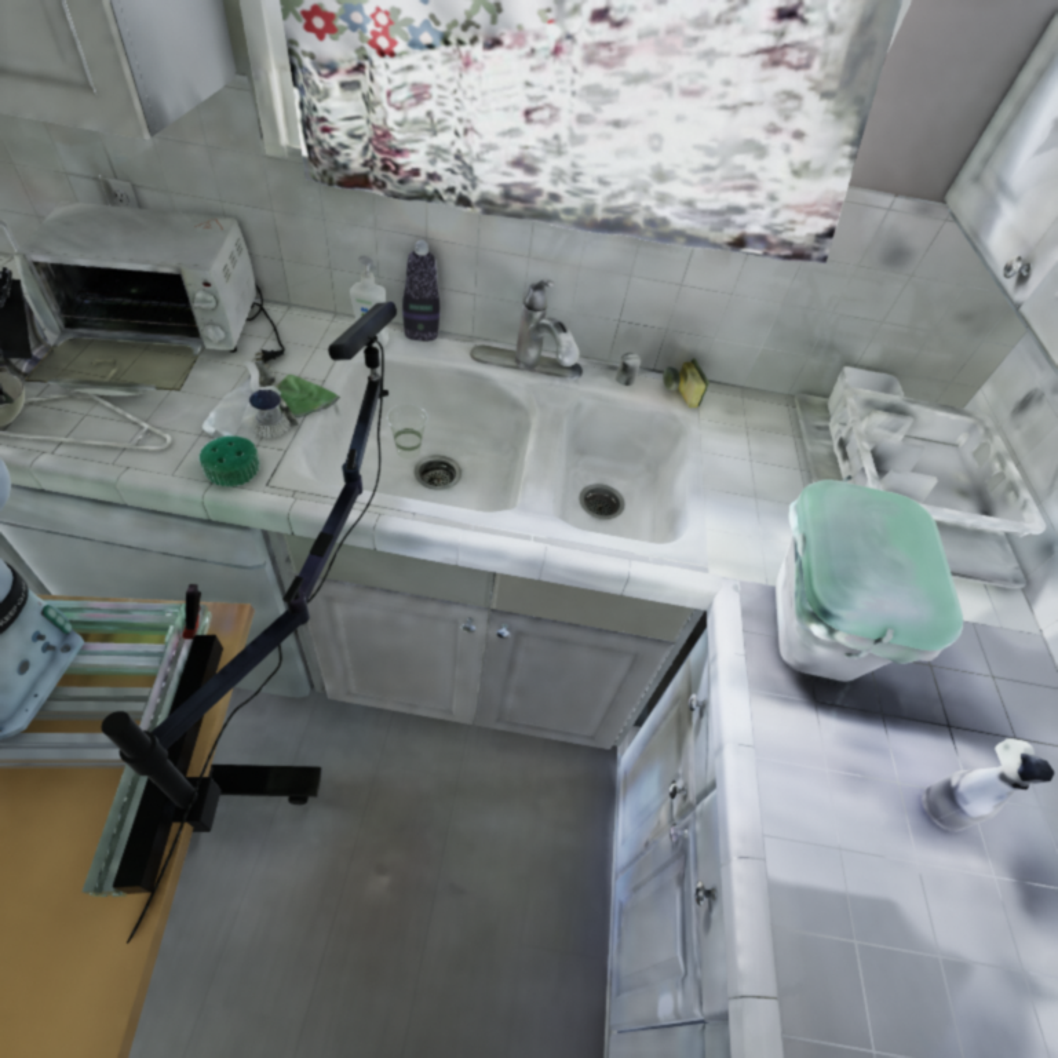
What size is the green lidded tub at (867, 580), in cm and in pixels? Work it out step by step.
Real span ≈ 30.0 cm
Edge pixels: (834, 480), (880, 667)
Apparent span = sqrt((880 - 834)^2 + (667 - 480)^2) = 193 px
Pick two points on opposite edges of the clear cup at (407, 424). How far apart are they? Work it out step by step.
Real span ≈ 12.9 cm
Edge pixels: (407, 403), (407, 458)
Apparent span = 458 - 403 = 55 px
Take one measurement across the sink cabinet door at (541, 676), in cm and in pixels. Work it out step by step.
Real span ≈ 38.7 cm
Edge pixels: (482, 666), (641, 695)
Apparent span = sqrt((641 - 482)^2 + (695 - 666)^2) = 162 px
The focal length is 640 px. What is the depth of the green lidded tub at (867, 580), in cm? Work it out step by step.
Depth = focal length * real span / apparent span = 640 * 30.0 / 193 = 99.5 cm
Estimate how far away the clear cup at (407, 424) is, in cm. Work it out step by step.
Depth = focal length * real span / apparent span = 640 * 12.9 / 55 = 150.1 cm
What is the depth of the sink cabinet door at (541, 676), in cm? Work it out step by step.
Depth = focal length * real span / apparent span = 640 * 38.7 / 162 = 152.9 cm
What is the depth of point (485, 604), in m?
1.320
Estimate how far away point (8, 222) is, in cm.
147.8
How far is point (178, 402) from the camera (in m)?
1.298
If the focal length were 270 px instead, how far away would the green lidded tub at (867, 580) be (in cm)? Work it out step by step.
Depth = focal length * real span / apparent span = 270 * 30.0 / 193 = 42.0 cm
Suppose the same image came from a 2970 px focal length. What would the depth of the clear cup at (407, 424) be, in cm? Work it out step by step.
Depth = focal length * real span / apparent span = 2970 * 12.9 / 55 = 696.6 cm
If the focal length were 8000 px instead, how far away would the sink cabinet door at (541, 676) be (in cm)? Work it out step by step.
Depth = focal length * real span / apparent span = 8000 * 38.7 / 162 = 1911.1 cm
